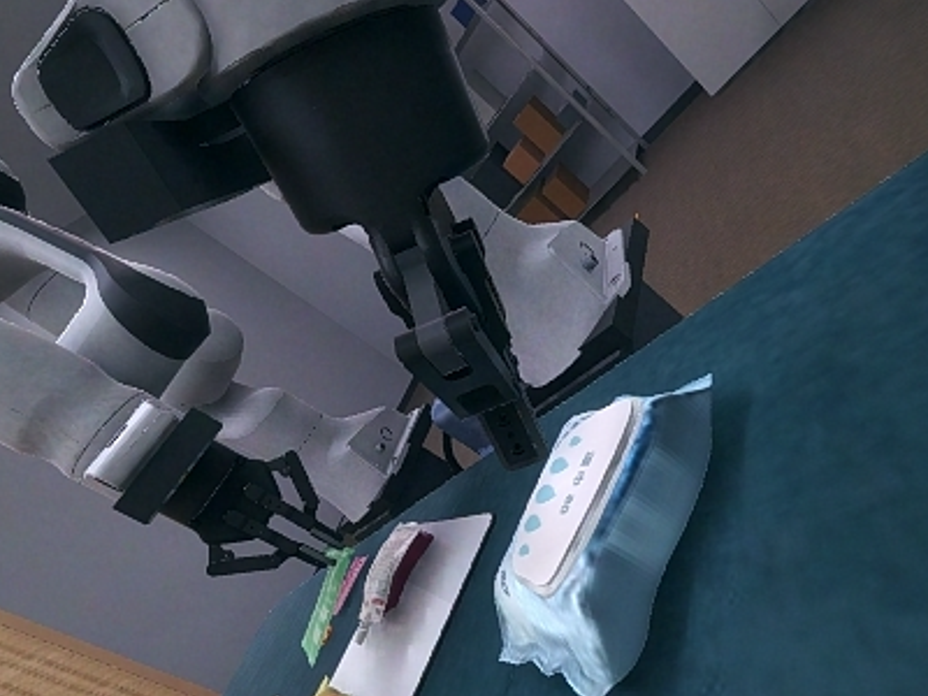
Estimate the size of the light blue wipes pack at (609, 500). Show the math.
Actual size ≈ 16.4 cm
Edge pixels: (547, 675), (647, 396)
Size in pixels = √((647 - 547)² + (675 - 396)²) = 296 px
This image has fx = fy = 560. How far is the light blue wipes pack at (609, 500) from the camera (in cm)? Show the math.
Distance from the camera = focal length · actual size / size in pixels = 560 · 16.4 / 296 = 31.0 cm
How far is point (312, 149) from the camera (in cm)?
16.7
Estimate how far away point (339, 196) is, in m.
0.173
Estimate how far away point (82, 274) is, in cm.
52.6
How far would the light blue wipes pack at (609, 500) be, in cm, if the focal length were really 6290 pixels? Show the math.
Distance from the camera = focal length · actual size / size in pixels = 6290 · 16.4 / 296 = 348.5 cm
